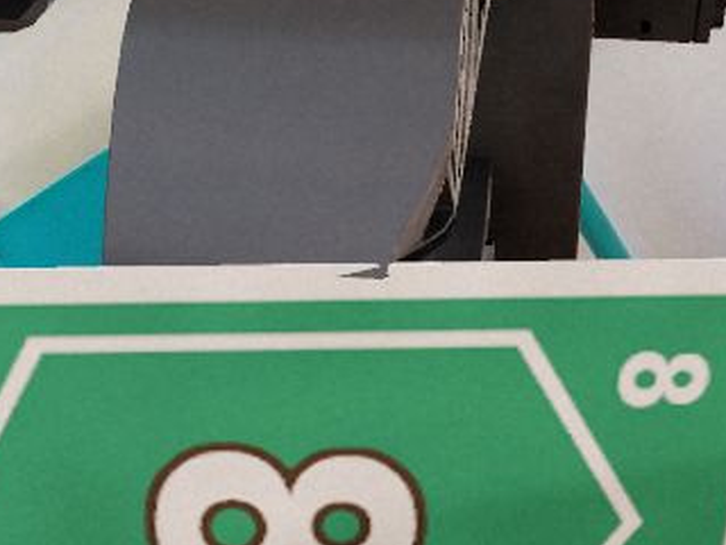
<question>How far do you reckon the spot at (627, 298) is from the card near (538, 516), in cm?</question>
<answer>I'd say 2.3 cm.</answer>
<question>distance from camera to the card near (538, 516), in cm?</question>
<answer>Maybe 12.7 cm.</answer>
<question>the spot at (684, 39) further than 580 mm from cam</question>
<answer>no</answer>
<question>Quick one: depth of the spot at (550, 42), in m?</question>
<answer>Looks like 0.210 m.</answer>
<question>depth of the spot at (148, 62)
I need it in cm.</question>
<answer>Depth: 11.7 cm.</answer>
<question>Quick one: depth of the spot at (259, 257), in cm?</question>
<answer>The spot at (259, 257) sits about 11.3 cm away.</answer>
